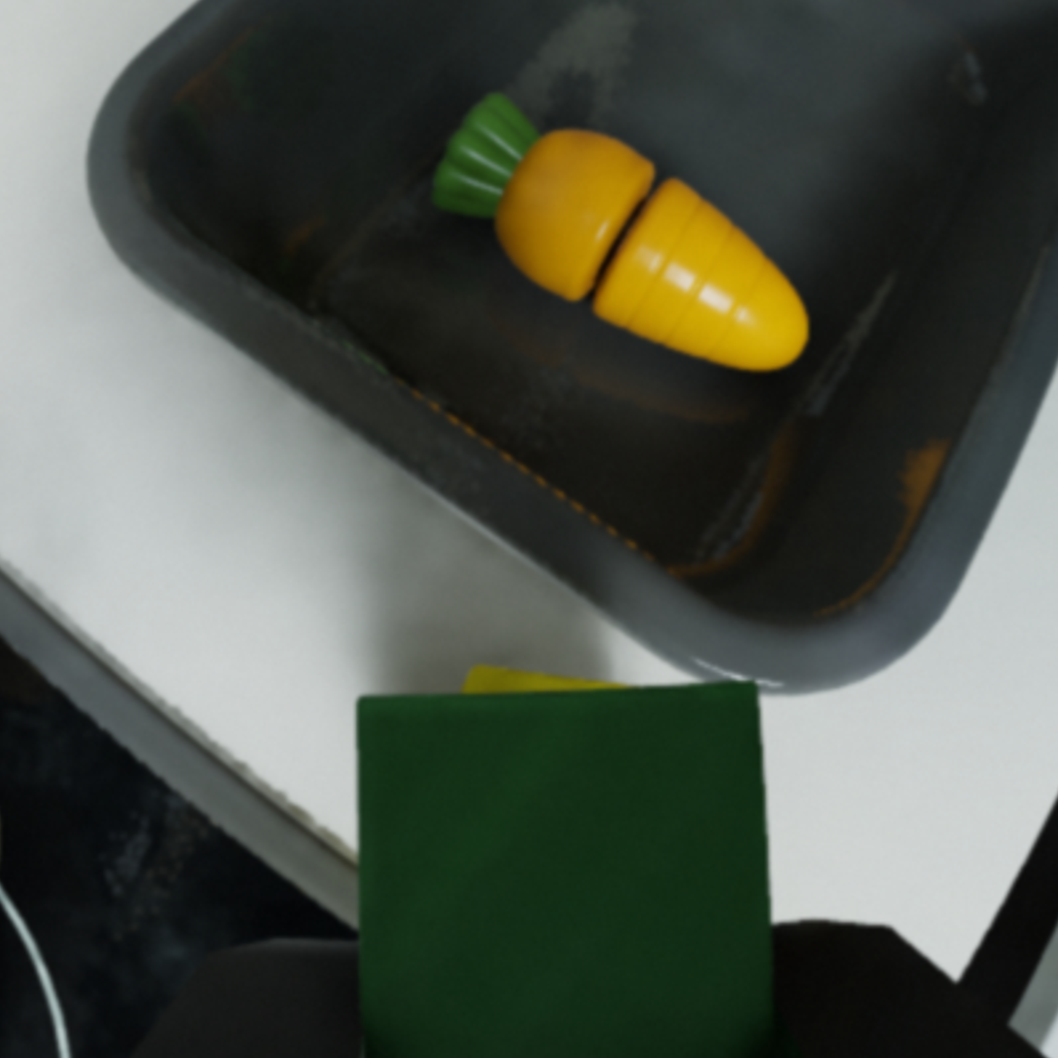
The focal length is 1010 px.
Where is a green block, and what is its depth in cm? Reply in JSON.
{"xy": [559, 918], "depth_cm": 5.5}
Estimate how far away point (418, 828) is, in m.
0.057
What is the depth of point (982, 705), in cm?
14.8
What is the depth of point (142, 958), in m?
0.130
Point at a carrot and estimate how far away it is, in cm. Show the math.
Position in the image: (591, 190)
Edges: (457, 133), (797, 355)
Size in the image = sqrt((797 - 457)^2 + (355 - 133)^2) = 406 px
Real size ≈ 8.9 cm
Distance = focal length * real size / size in the image = 1010 * 8.9 / 406 = 22.1 cm
